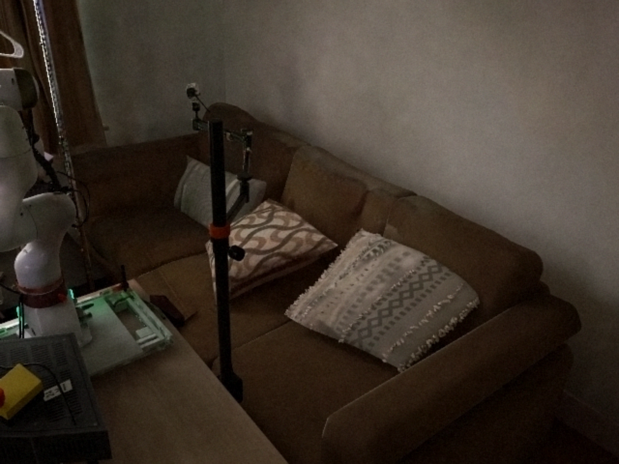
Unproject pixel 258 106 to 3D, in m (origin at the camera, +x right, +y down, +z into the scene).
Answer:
(-0.301, -0.743, 3.393)

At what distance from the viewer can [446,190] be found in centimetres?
251.9

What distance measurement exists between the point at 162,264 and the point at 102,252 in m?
0.421

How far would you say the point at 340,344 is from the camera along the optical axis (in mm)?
2094

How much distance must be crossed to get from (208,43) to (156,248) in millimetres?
1453

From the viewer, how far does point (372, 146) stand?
2.778 meters

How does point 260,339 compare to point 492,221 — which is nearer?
point 260,339

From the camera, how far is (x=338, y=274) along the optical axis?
84.15 inches

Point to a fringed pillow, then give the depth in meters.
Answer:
(379, 318), 1.968 meters

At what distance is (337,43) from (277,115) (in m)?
0.666

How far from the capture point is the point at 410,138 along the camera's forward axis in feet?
8.477

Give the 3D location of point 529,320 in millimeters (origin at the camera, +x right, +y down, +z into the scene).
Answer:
(700, 281, 1819)

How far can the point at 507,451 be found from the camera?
6.289 feet

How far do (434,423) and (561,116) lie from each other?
1.200m

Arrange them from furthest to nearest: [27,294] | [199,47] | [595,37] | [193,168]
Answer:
[199,47] > [193,168] > [595,37] > [27,294]

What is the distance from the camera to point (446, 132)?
7.957 ft

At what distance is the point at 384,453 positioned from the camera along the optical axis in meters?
1.391

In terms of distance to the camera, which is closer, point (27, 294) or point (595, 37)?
point (27, 294)
